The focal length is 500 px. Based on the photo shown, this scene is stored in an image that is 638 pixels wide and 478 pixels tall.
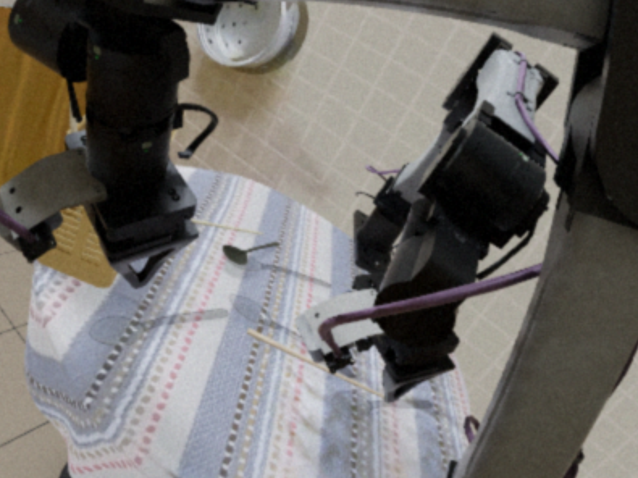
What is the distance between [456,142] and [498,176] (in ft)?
0.125

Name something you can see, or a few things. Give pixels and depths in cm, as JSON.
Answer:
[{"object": "clear plastic spoon", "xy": [112, 333], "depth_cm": 44.5}]

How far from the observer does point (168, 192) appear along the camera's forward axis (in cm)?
31.8

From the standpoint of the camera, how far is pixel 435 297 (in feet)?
0.830

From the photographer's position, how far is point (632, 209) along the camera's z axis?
159 mm

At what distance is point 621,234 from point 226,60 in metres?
1.197

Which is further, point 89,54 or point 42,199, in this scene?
point 42,199

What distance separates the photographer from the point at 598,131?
0.157 meters

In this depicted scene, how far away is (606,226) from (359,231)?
679mm

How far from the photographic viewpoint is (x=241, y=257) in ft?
2.147

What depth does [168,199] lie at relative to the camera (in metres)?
0.315

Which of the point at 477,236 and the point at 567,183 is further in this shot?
the point at 477,236

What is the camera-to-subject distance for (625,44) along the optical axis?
14.4cm

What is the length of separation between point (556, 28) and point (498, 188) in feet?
0.556

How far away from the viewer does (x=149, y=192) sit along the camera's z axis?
1.029 ft

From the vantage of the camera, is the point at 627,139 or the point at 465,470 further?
the point at 465,470

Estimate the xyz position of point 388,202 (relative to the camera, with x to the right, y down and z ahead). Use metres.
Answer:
(0.111, -0.058, 0.789)

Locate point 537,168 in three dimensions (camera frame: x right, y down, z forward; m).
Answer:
(0.158, -0.051, 0.334)
